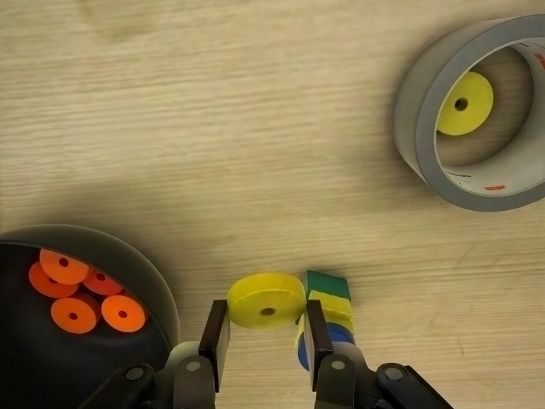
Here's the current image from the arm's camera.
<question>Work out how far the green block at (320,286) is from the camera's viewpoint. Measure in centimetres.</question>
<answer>25.4 centimetres.</answer>
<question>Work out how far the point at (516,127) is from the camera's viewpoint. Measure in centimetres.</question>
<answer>22.1 centimetres.</answer>
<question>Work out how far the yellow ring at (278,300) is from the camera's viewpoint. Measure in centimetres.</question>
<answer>15.7 centimetres.</answer>
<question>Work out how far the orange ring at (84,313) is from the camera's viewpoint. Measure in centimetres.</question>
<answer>28.3 centimetres.</answer>
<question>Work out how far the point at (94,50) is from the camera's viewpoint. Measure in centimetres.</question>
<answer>21.6 centimetres.</answer>
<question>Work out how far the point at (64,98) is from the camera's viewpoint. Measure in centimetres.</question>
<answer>22.9 centimetres.</answer>
